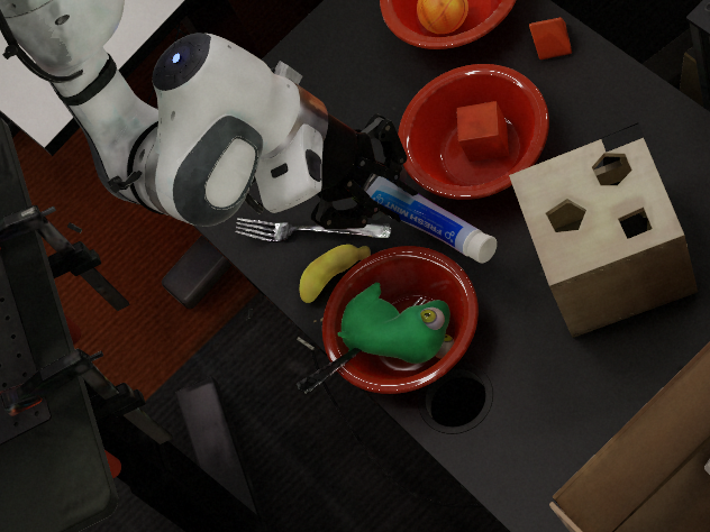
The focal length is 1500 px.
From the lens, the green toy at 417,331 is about 1.6 m away.
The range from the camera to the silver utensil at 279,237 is 1.8 m.
